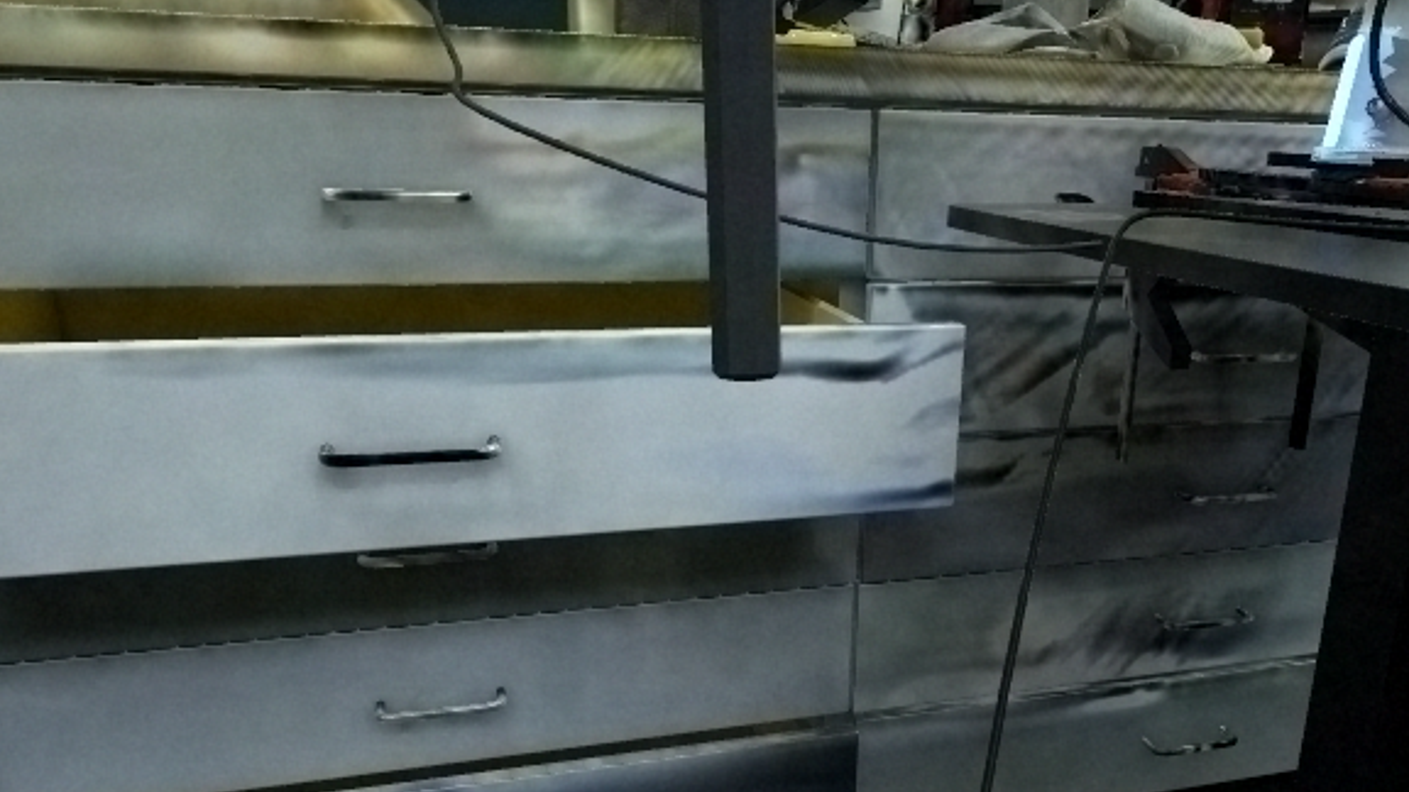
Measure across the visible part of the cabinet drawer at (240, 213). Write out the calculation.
Physical span ≈ 14.2 cm
Edge pixels: (240, 88), (240, 286)
Span in the image = 286 - 88 = 198 px
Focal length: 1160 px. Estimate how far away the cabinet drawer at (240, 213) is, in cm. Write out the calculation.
Depth = focal length · physical span / span in the image = 1160 · 14.2 / 198 = 83.2 cm
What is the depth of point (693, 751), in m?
1.083
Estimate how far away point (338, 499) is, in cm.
73.7
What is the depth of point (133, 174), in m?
0.828
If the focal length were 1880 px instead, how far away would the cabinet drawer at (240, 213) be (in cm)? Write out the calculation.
Depth = focal length · physical span / span in the image = 1880 · 14.2 / 198 = 134.8 cm
